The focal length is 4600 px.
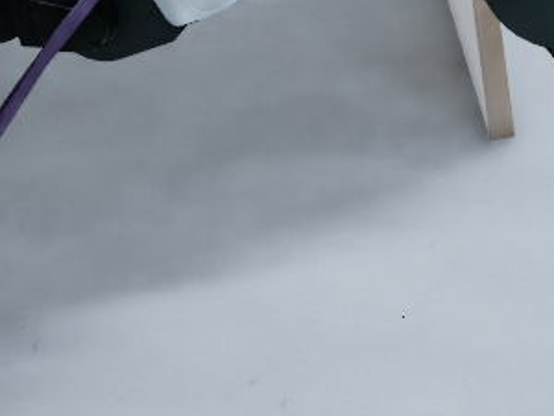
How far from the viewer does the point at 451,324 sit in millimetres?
2413

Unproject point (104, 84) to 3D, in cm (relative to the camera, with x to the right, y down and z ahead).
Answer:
(-10.0, -7.1, 265.9)

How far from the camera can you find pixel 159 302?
2.468m

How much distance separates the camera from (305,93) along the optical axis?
8.595ft

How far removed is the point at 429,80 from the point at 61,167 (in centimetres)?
21.4

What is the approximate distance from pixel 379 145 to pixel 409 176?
38 mm

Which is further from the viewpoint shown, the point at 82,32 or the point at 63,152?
the point at 63,152

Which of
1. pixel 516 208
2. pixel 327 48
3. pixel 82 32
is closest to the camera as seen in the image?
pixel 82 32

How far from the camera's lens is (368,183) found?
253.4 cm

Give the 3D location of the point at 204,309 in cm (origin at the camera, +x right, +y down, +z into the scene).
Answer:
(-3.9, 5.4, 245.7)

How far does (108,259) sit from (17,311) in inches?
2.44

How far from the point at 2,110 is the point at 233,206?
38.6 centimetres

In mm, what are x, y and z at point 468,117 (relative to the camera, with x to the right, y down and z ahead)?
(107, -51, 2575)

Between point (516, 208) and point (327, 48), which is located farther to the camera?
point (327, 48)

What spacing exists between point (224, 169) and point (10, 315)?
0.540 ft

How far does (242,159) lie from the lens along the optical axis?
8.438 ft

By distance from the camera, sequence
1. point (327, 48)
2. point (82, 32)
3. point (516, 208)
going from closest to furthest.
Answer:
point (82, 32) → point (516, 208) → point (327, 48)

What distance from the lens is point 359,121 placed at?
258.8cm

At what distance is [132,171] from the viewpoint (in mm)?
2579

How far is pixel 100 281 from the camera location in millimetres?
2492

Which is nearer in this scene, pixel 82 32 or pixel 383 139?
pixel 82 32

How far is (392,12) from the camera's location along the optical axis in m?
2.679

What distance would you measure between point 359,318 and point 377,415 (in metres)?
0.087
